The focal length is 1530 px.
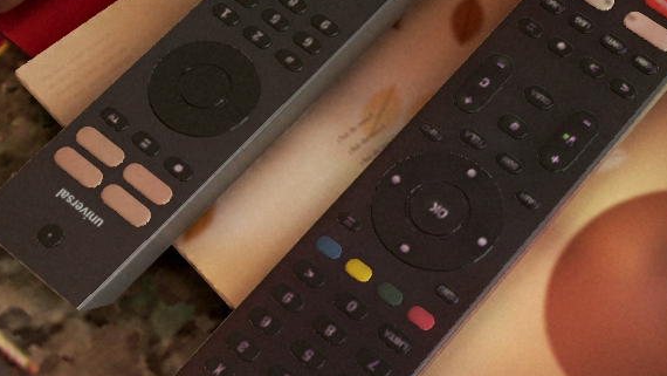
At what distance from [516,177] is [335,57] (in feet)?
0.21

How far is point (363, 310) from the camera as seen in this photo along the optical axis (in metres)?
0.40

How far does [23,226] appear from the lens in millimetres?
410

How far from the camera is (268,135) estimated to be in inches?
16.94

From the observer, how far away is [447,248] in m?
0.41

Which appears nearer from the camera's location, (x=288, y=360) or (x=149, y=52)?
(x=288, y=360)

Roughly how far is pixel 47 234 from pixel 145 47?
7.4cm

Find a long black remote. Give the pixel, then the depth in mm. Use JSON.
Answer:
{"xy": [493, 192], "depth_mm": 413}

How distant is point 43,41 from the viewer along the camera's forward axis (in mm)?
468

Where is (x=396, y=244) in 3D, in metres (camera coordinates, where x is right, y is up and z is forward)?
(0.017, -0.015, 0.407)

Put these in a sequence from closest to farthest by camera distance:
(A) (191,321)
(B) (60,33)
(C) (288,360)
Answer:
1. (C) (288,360)
2. (A) (191,321)
3. (B) (60,33)

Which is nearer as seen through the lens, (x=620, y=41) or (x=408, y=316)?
(x=408, y=316)

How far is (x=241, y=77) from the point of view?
0.43 m

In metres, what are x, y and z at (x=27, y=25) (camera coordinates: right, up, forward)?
(-0.094, 0.050, 0.471)

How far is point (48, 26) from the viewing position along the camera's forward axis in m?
0.47

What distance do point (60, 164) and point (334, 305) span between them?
8.5 centimetres

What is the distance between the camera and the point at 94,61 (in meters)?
0.45

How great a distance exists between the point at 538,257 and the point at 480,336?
2.9cm
